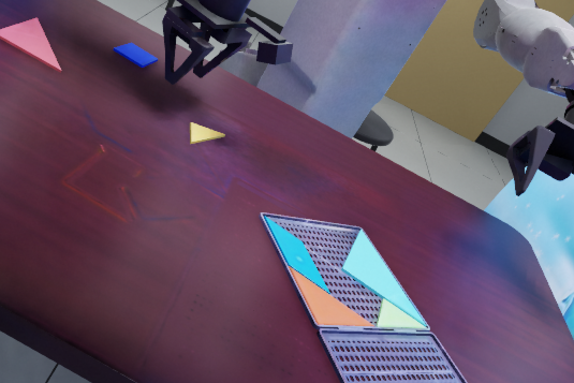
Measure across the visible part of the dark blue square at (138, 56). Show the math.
Real size ≈ 5.1 cm
Opposite edges: (121, 45), (151, 64)
Size in pixels = √((151 - 121)² + (64 - 45)²) = 36 px
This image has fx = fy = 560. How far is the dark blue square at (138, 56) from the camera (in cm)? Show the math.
Depth = focal length · real size / size in pixels = 560 · 5.1 / 36 = 79.3 cm
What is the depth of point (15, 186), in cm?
47.8
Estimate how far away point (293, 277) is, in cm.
53.3
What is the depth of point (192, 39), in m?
0.633
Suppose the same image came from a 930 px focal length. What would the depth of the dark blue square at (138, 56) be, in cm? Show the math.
Depth = focal length · real size / size in pixels = 930 · 5.1 / 36 = 131.8 cm
